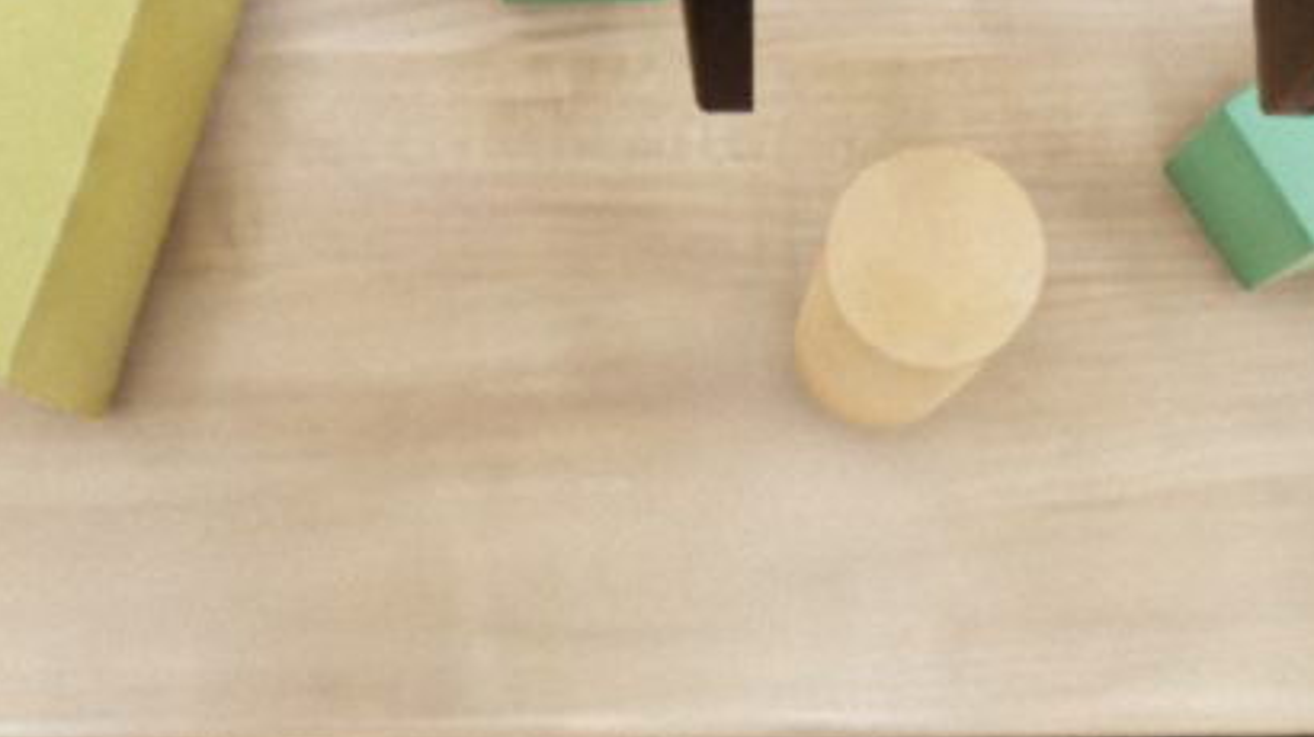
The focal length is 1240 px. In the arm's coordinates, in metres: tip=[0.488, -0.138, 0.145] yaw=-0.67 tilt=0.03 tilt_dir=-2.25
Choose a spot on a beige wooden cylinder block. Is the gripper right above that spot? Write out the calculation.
Beige wooden cylinder block: at (882, 344)
Where the gripper would land: (942, 180)
Error right in the image ≈ -0.011 m
Error up in the image ≈ -0.028 m
Image right, in the arm's axes = (cos(yaw), sin(yaw)) = (cos(-0.67), sin(-0.67)) = (0.784, -0.621)
Image up, in the arm's axes = (-sin(yaw), cos(yaw)) = (0.621, 0.784)
Move = error right * image right + error up * image up = -0.011 * (0.784, -0.621) + (-0.028) * (0.621, 0.784) = (-0.026, -0.015) m
Goal = tip + move = (0.488, -0.138) + (-0.026, -0.015) = (0.462, -0.153) m
Length of the move = sqrt((-0.026)^2 + (-0.015)^2) = 0.030 m
Lined up (within 0.02 m)? 0.030 >= 0.02, so no
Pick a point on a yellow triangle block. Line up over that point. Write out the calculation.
Yellow triangle block: at (11, 84)
Where the gripper would land: (942, 180)
Error right in the image ≈ -0.176 m
Error up in the image ≈ 0.032 m
Image right, in the arm's axes = (cos(yaw), sin(yaw)) = (cos(-0.67), sin(-0.67)) = (0.784, -0.621)
Image up, in the arm's axes = (-sin(yaw), cos(yaw)) = (0.621, 0.784)
Move = error right * image right + error up * image up = -0.176 * (0.784, -0.621) + 0.032 * (0.621, 0.784) = (-0.118, 0.134) m
Goal = tip + move = (0.488, -0.138) + (-0.118, 0.134) = (0.370, -0.004) m
Length of the move = sqrt((-0.118)^2 + 0.134^2) = 0.179 m
Already lined up (within 0.02 m)? 0.179 >= 0.02, so no
